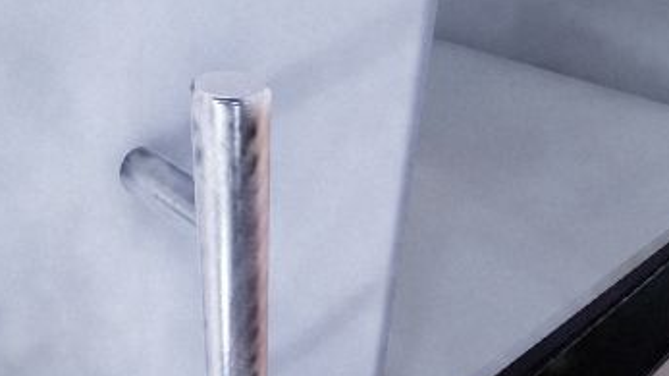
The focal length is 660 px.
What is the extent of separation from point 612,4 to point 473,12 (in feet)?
0.54

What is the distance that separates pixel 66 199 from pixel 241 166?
41 mm

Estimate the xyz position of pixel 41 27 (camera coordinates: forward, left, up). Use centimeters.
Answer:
(9.8, 4.5, 2.4)

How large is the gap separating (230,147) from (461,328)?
0.30 metres

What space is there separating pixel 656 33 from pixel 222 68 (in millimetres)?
675

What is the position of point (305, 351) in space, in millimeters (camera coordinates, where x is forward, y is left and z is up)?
(185, 8, -46)

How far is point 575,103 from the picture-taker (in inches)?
27.41

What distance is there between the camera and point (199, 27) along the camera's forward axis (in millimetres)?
119

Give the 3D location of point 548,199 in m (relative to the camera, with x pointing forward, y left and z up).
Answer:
(0.507, -0.156, -0.009)

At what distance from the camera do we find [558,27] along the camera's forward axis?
0.77m

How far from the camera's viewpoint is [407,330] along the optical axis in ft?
1.18

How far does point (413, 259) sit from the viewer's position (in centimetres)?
42.1

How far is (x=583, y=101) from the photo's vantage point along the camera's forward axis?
0.70 meters

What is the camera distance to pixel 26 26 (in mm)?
96

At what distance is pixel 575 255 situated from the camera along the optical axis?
1.447 ft

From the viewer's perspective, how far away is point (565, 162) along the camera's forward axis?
1.860 ft
